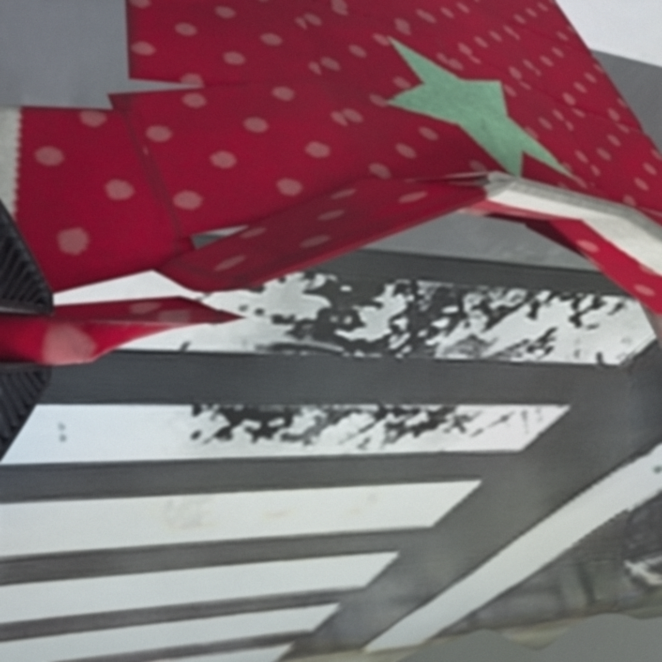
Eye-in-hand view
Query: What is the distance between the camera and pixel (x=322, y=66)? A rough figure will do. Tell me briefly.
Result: 33 centimetres from the camera.
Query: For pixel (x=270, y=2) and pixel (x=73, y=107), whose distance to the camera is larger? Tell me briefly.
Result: It would be pixel (x=270, y=2).
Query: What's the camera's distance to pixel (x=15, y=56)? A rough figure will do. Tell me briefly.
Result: The depth is 145 centimetres.
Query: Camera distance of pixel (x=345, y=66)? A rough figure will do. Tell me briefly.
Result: It's about 34 centimetres away.
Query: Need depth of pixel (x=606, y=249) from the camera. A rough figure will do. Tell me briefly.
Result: It's 31 centimetres away.
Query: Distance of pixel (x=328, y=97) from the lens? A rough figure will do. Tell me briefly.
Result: Its depth is about 31 centimetres.
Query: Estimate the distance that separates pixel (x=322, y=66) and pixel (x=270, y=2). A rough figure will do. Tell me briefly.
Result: About 5 centimetres apart.
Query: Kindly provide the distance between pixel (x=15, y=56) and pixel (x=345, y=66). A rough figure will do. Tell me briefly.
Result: It comes to 132 centimetres.
